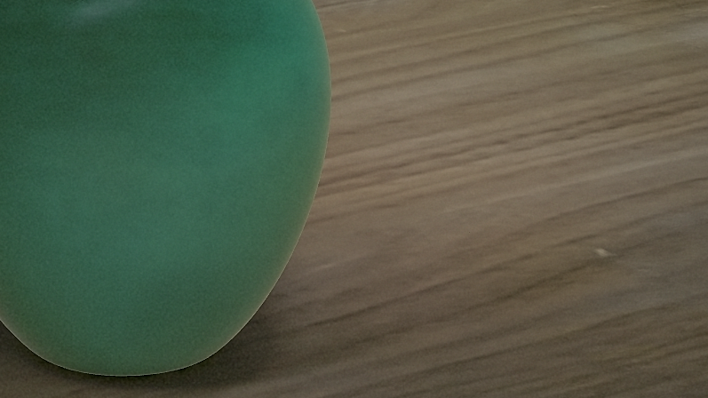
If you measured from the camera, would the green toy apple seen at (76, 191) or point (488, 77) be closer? Closer: the green toy apple seen at (76, 191)
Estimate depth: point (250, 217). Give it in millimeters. 573 millimetres or so.
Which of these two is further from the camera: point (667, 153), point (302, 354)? The more distant is point (667, 153).
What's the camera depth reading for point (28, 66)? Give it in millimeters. Depth: 556 millimetres.
